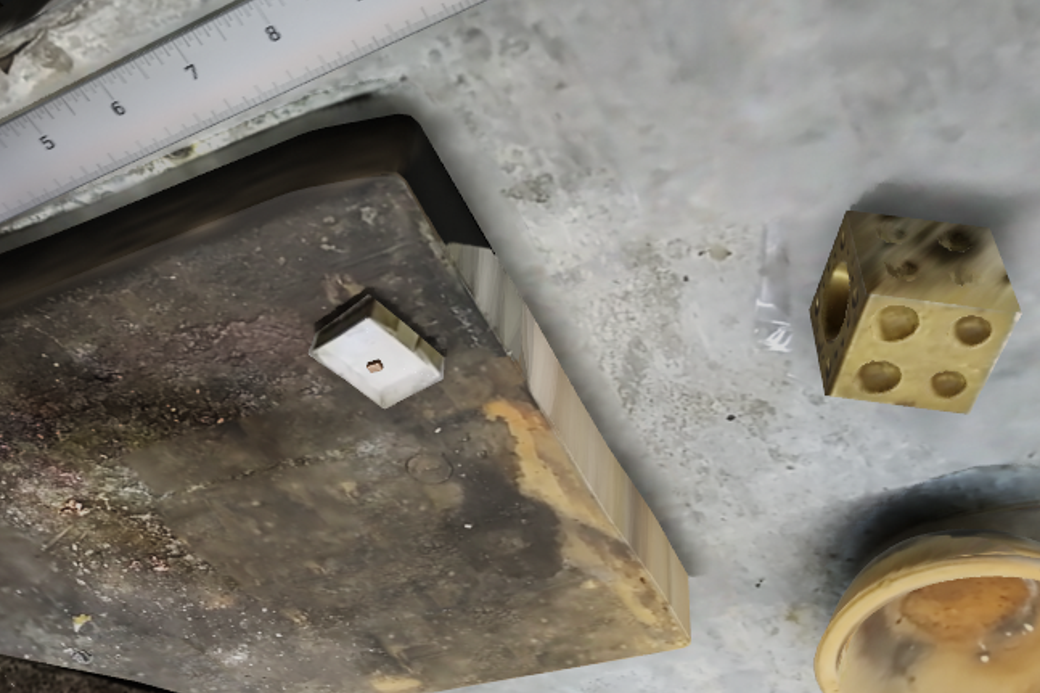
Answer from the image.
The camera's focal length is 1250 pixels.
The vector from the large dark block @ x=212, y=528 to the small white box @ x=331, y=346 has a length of 10.5cm.
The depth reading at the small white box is 33.5cm.
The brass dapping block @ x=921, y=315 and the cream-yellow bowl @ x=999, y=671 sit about 18.2cm from each other.
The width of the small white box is 3.1cm.
